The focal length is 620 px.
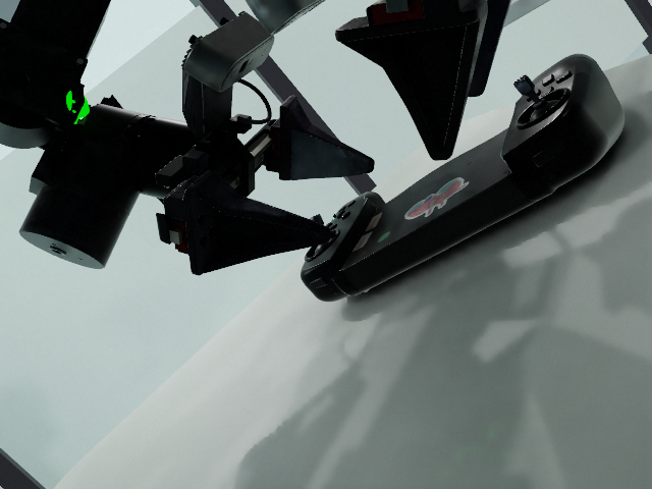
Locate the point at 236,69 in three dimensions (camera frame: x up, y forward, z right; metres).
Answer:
(0.101, 0.361, -0.052)

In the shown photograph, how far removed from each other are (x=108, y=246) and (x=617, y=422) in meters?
0.346

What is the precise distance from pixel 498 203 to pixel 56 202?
280mm

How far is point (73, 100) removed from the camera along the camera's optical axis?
419mm

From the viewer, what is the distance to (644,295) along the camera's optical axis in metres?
0.212

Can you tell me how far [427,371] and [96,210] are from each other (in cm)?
25.5

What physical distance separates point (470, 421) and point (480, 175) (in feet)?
0.550

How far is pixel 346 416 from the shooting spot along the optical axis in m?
0.293

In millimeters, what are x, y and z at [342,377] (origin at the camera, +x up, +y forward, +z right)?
(-71, 333, 9)

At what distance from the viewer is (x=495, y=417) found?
215 millimetres

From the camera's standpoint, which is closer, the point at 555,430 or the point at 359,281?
the point at 555,430

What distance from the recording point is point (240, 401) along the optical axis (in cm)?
41.7

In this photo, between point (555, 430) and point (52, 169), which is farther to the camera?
point (52, 169)

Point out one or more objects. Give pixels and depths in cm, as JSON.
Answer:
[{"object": "black remote control", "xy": [467, 187], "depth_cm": 35.0}]

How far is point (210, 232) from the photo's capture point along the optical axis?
38.5 centimetres

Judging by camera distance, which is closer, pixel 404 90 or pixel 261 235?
pixel 404 90

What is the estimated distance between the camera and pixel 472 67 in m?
0.272

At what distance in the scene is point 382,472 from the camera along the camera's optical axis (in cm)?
23.5
